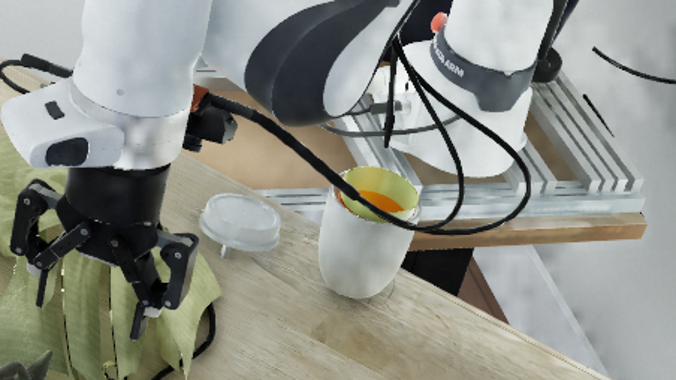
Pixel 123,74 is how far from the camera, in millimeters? about 1136 mm
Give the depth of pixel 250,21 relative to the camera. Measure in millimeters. about 1153 mm
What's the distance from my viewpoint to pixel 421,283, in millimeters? about 1642 mm
